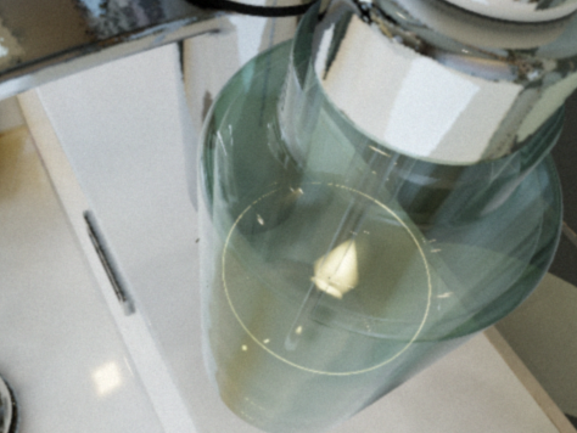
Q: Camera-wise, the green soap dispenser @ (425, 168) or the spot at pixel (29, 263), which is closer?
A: the green soap dispenser @ (425, 168)
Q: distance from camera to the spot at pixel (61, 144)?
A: 0.227 metres
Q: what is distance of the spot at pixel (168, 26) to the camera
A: 0.117 metres
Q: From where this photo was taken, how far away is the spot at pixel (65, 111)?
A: 0.236 metres
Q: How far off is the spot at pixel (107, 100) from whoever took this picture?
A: 0.243 metres
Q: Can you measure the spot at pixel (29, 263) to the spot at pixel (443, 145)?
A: 0.323 metres
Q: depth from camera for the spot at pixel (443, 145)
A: 0.066 metres
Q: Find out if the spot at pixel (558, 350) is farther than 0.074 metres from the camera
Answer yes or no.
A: yes
